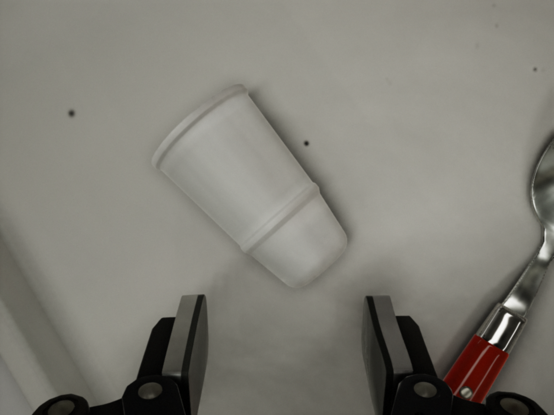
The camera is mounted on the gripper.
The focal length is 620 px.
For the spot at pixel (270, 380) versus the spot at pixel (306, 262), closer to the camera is the spot at pixel (306, 262).
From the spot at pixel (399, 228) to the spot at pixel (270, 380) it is 3.2 inches.
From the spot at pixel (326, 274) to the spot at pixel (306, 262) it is 1.3 inches.
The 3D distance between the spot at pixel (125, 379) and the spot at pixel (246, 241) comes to 3.7 inches.
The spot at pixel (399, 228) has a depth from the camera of 9.5 inches.
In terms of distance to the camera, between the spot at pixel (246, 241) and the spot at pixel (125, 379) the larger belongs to the spot at pixel (125, 379).
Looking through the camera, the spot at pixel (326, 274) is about 9.7 inches away.
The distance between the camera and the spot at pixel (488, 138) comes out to 9.2 inches.
